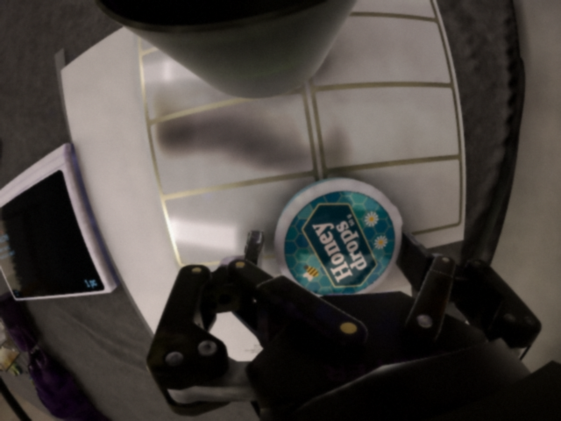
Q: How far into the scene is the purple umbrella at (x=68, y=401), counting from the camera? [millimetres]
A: 199 millimeters
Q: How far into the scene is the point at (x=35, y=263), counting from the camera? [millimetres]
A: 162 millimeters
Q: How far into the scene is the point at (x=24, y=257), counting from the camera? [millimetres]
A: 162 millimeters
